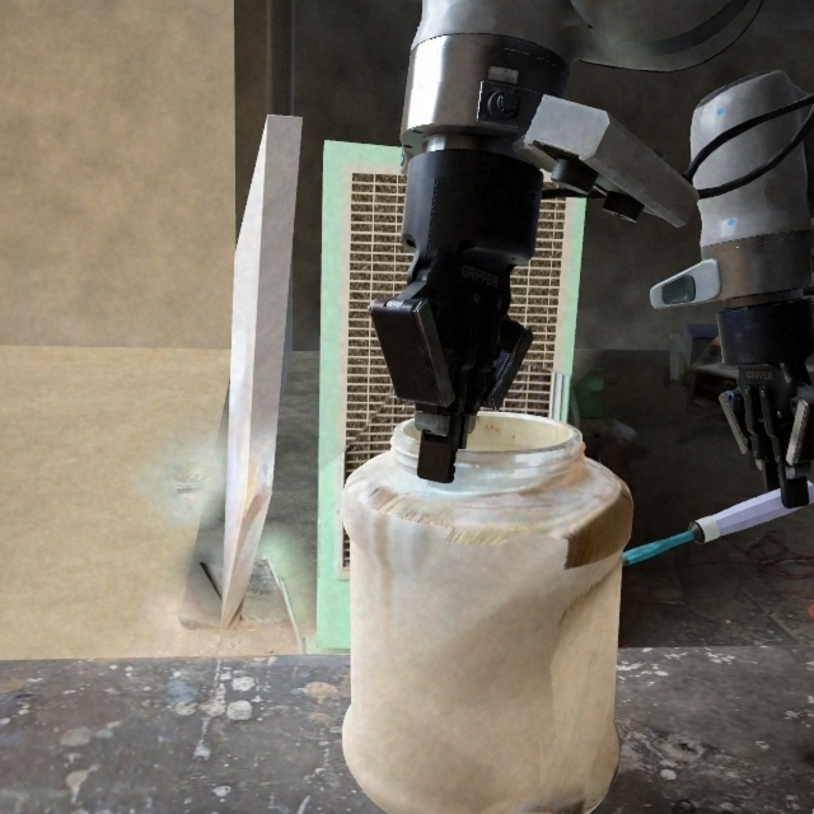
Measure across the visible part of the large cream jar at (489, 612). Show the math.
Actual span ≈ 15.7 cm
Opposite edges: (351, 612), (619, 612)
Apparent span = 619 − 351 = 268 px
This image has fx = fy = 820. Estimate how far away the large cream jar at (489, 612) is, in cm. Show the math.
Depth = focal length × actual span ÷ apparent span = 820 × 15.7 ÷ 268 = 48.0 cm
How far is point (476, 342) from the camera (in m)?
0.442
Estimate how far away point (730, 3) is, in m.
0.387
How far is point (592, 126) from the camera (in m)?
0.354
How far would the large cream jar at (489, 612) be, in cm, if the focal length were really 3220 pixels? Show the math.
Depth = focal length × actual span ÷ apparent span = 3220 × 15.7 ÷ 268 = 188.6 cm
